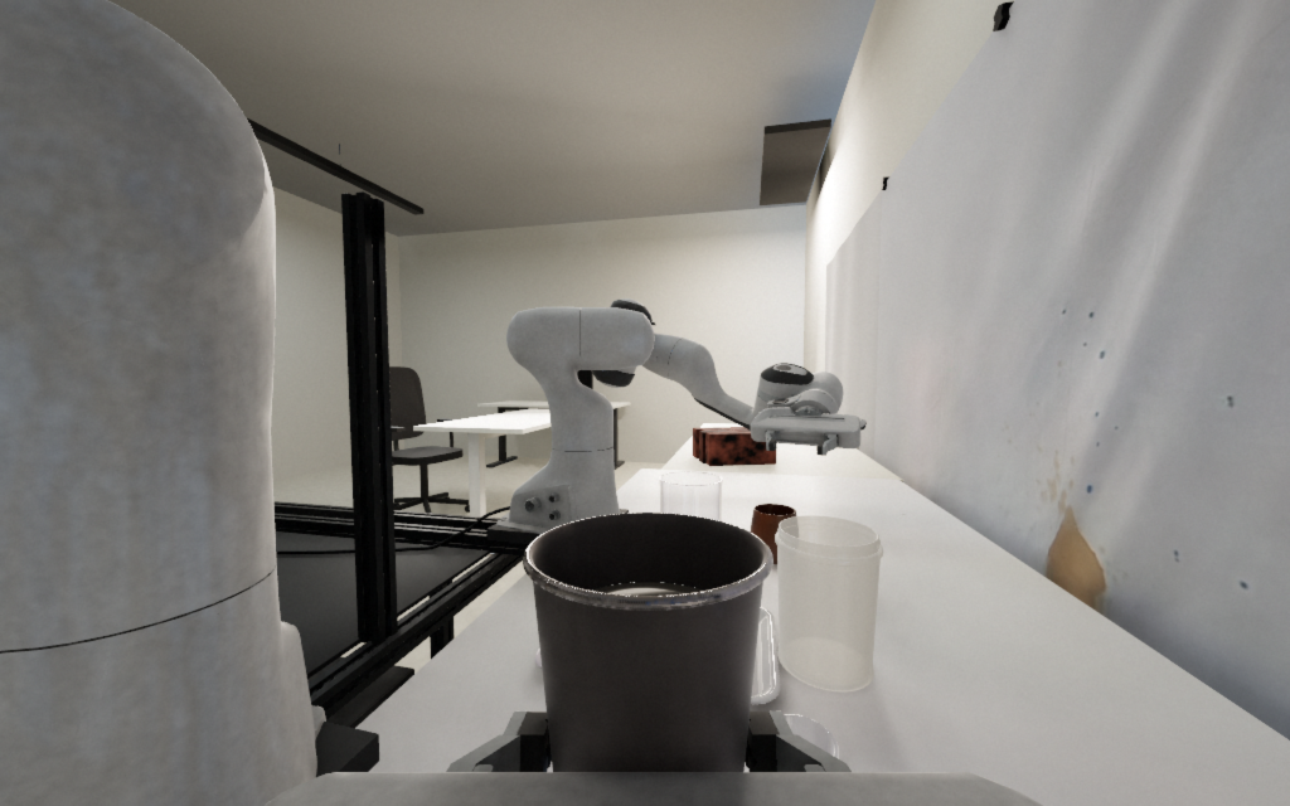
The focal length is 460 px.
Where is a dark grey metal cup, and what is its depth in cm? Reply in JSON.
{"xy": [640, 600], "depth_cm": 12.5}
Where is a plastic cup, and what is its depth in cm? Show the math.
Position in the image: (839, 550)
Edges: (778, 603), (876, 603)
Size in the image = 876 - 778 = 98 px
Physical size ≈ 8.9 cm
Depth = focal length · physical size / size in the image = 460 · 8.9 / 98 = 41.8 cm
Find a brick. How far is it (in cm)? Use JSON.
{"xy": [722, 445], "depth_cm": 150.3}
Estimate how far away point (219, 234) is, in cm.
17.4
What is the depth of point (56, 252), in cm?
14.8
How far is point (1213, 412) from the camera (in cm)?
48.6
